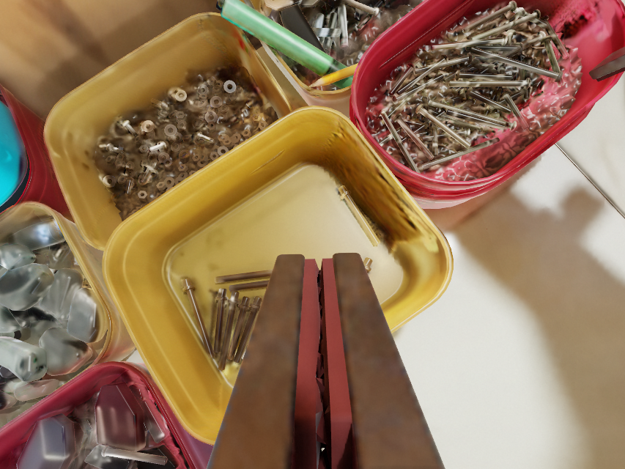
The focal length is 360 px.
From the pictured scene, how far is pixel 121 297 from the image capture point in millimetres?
239

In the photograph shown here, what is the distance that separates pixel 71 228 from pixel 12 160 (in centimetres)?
6.8

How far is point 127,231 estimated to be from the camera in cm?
25.0

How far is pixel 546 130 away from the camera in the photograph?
0.276 metres

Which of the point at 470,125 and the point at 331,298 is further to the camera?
the point at 470,125

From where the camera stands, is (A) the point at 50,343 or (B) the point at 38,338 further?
(B) the point at 38,338

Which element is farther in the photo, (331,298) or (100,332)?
(100,332)

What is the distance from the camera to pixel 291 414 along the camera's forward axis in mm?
34

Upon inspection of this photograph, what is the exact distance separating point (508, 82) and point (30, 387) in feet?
1.467

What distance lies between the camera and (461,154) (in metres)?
0.275

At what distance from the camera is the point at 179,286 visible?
0.984ft

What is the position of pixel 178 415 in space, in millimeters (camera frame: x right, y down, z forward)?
(-80, 108, 216)

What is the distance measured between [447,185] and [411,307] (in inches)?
3.26

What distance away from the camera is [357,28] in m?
0.348

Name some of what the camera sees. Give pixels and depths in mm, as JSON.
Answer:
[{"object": "yellow bin", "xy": [160, 68], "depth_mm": 347}, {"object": "long screw", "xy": [487, 142], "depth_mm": 274}, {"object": "long bolt", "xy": [251, 316], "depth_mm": 285}]

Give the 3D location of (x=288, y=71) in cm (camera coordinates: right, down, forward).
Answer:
(-2.0, -13.5, 30.1)

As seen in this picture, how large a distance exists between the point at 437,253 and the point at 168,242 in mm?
206

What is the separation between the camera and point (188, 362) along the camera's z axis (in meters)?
0.260
